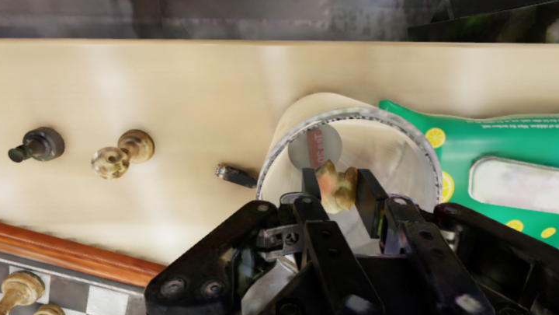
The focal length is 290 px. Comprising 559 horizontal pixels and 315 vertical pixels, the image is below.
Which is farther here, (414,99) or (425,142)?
(414,99)

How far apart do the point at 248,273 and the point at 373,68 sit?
0.201m

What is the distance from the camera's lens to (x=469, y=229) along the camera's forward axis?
107mm

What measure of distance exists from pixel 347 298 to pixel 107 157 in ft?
0.692

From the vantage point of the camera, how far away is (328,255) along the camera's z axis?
0.085 metres

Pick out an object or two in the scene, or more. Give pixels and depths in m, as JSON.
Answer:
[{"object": "black usb cable", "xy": [245, 180], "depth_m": 0.273}]

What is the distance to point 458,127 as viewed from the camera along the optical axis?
0.775 ft

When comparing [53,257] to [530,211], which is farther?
[53,257]

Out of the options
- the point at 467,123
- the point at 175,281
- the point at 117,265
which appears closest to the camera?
the point at 175,281

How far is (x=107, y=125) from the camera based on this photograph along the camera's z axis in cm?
26.7

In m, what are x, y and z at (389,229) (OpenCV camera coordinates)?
(0.043, 0.028, 0.116)

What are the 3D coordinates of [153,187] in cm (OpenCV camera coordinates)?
(-12.3, 2.9, 28.7)

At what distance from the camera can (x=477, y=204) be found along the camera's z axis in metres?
0.254

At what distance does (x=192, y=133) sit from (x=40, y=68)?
136 millimetres

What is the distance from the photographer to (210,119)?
0.867 ft

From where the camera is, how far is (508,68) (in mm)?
247

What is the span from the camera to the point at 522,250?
0.307ft

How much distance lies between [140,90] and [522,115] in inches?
12.80
